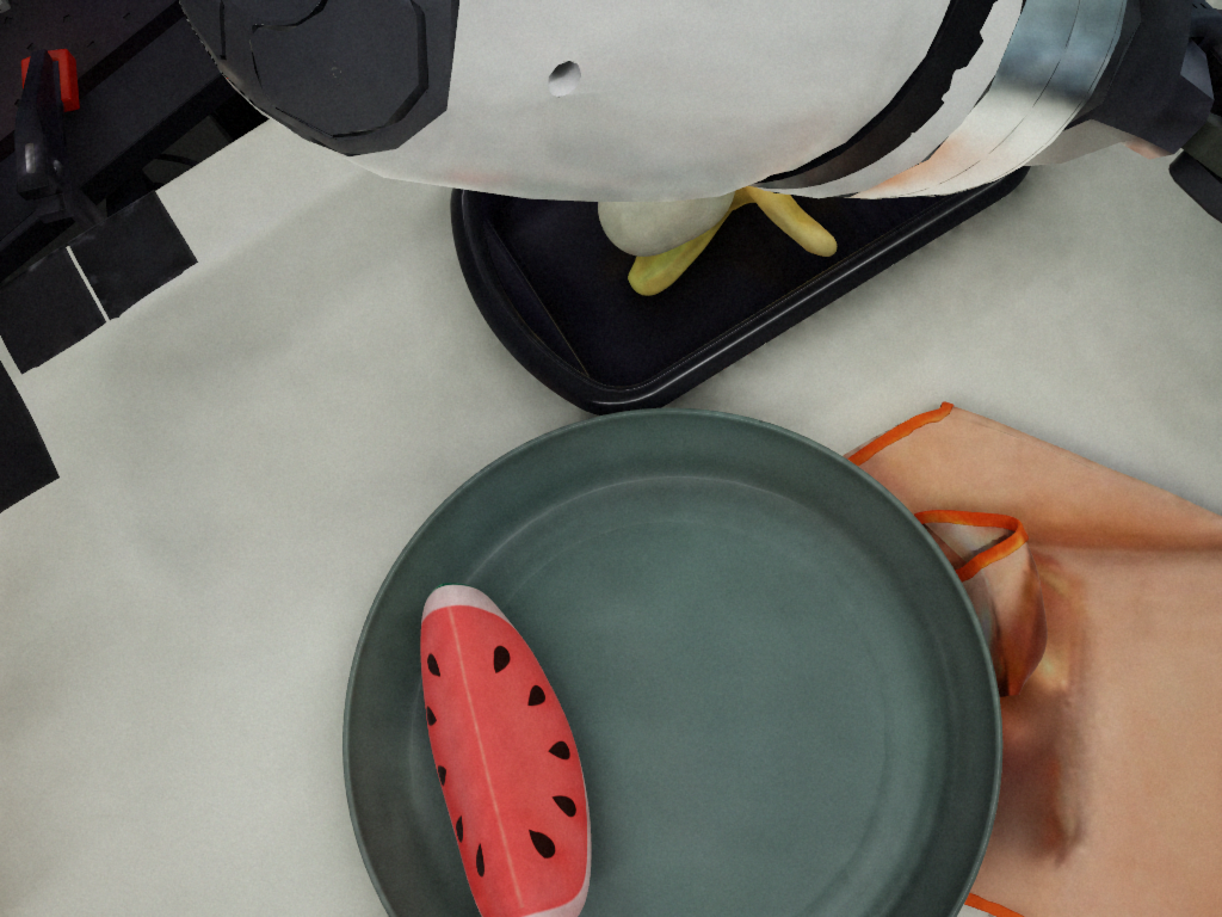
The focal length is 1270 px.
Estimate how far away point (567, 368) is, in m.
0.54
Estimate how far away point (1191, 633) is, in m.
0.49
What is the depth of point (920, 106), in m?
0.23
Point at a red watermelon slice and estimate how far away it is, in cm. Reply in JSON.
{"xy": [518, 773], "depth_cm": 46.1}
